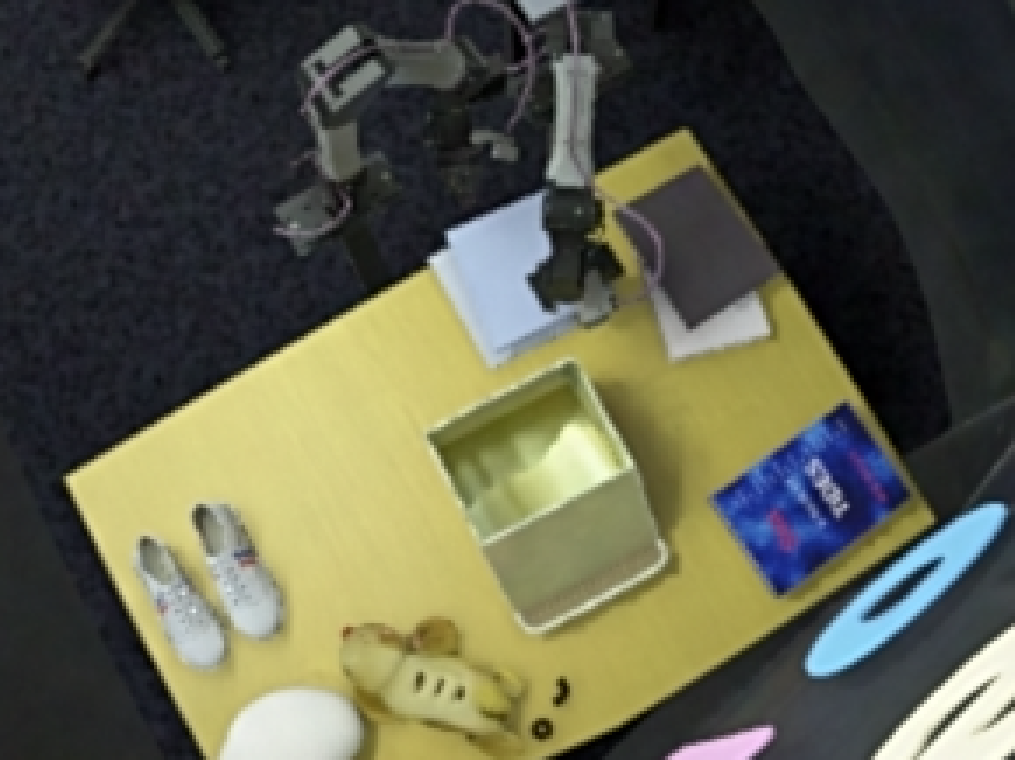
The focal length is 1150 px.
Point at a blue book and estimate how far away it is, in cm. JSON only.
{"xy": [827, 481], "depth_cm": 178.2}
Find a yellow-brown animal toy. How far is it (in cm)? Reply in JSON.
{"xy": [432, 677], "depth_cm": 172.1}
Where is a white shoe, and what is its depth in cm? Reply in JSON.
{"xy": [222, 530], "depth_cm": 183.4}
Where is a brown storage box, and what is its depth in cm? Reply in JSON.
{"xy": [561, 516], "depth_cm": 167.7}
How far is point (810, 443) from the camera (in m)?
1.794
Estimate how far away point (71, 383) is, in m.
2.668
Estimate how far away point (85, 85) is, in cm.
281.0
